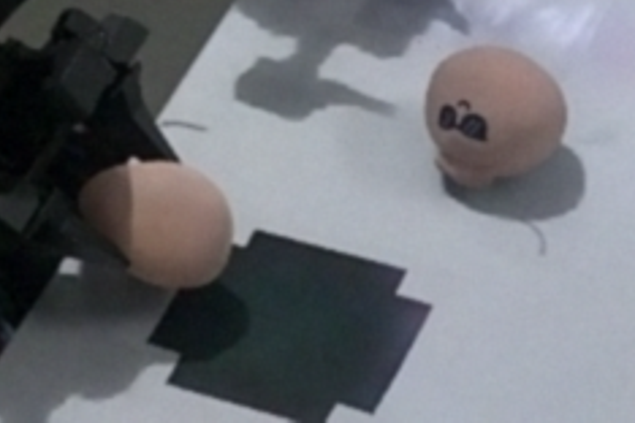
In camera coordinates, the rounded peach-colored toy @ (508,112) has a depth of 14 ft.
